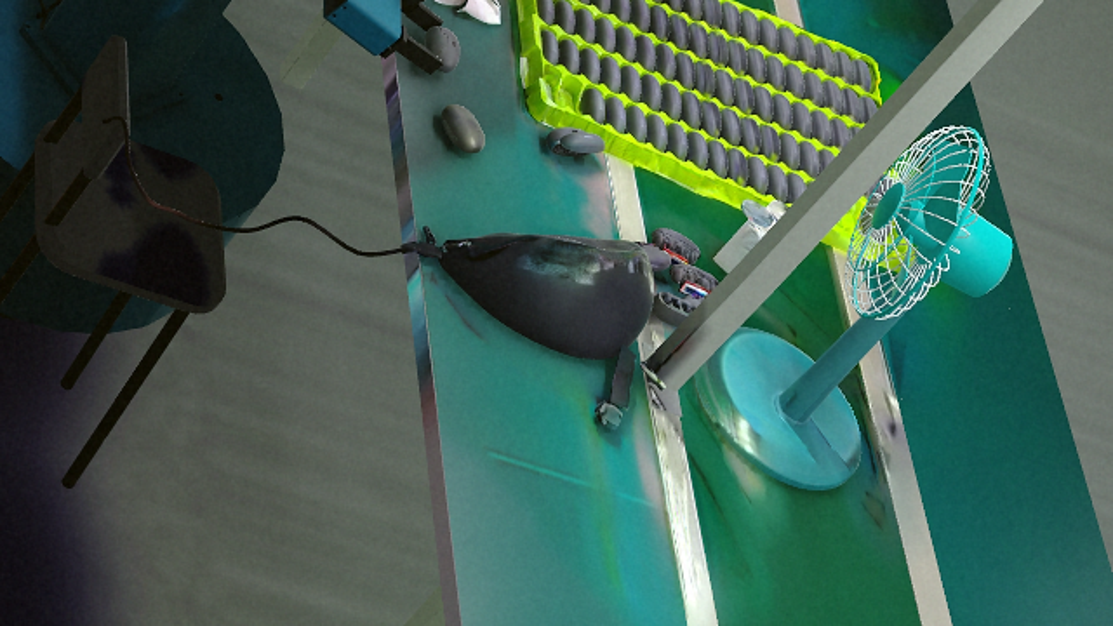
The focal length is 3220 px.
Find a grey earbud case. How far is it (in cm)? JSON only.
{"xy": [453, 120], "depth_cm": 381.0}
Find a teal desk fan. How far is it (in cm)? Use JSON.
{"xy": [802, 423], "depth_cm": 381.3}
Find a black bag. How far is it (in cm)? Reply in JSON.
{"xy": [574, 310], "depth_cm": 365.9}
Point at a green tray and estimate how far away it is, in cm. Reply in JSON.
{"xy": [562, 91], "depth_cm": 401.3}
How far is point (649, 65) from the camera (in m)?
4.117
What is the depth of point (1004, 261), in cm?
361.6
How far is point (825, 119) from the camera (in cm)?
425.8
